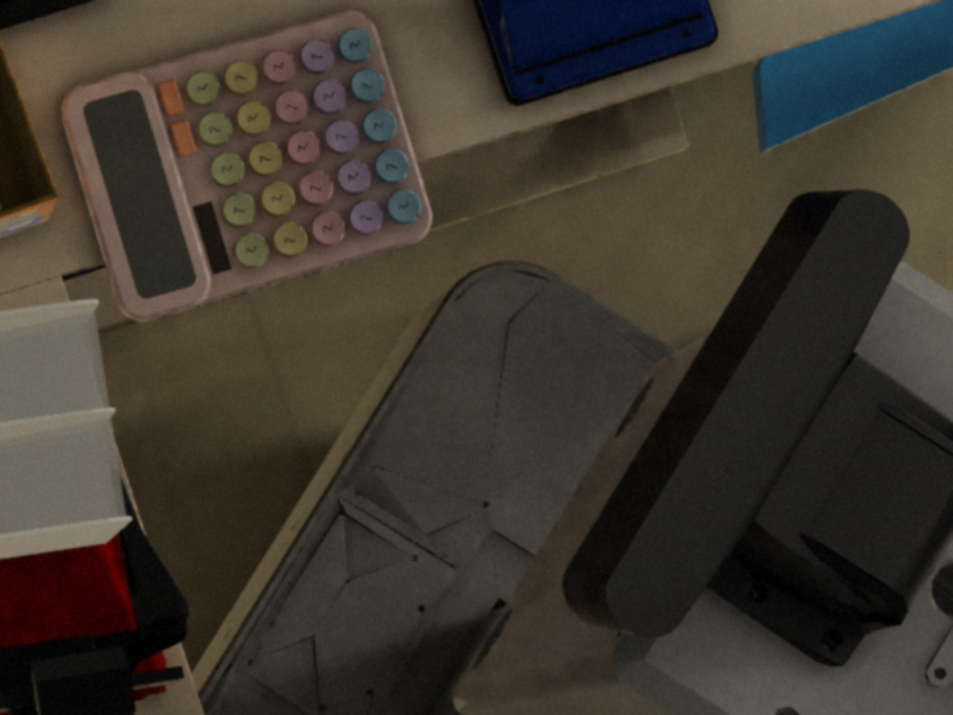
[INFO] the pink calculator near column 266, row 109 to the white plastic organizer near column 33, row 392 dist: 0.30 m
[INFO] the pink calculator width, estimated: 0.17 m
[INFO] the white plastic organizer depth (from camera): 2.23 m
